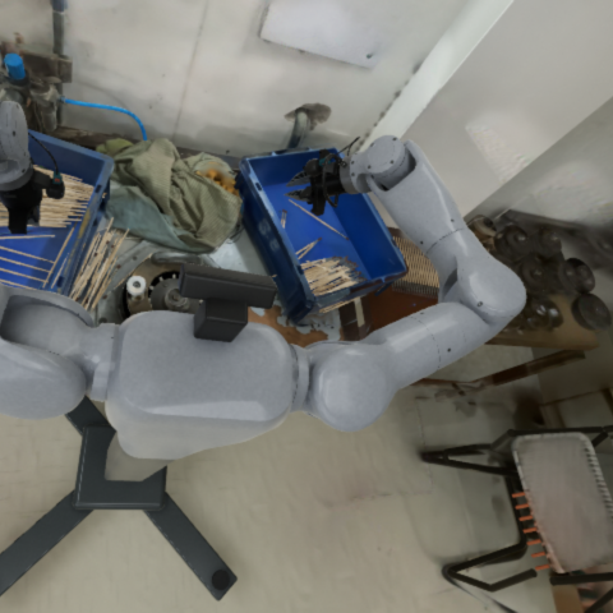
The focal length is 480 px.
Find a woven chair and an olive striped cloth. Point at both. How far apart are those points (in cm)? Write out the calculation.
Woven chair: at (576, 526), depth ≈ 165.0 cm
Olive striped cloth: at (198, 210), depth ≈ 118.6 cm
Offset in the image plane ≈ 157.5 cm
Depth offset = 165.0 - 118.6 = 46.4 cm
Straight-line distance = √(offset in the image plane² + depth offset²) = √(157.5² + 46.4²) = 164.2 cm
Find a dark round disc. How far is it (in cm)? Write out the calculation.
Location: (598, 313)
Edges: (580, 295), (604, 330)
Apparent size = √((604 - 580)² + (330 - 295)²) = 42 px
True size ≈ 13.6 cm
Distance from the camera = focal length × true size / apparent size = 480 × 13.6 / 42 = 155.4 cm
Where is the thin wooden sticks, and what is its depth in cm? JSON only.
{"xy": [100, 252], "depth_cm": 108.4}
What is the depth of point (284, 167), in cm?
127.7
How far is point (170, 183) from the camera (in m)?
1.161
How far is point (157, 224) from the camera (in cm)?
114.2
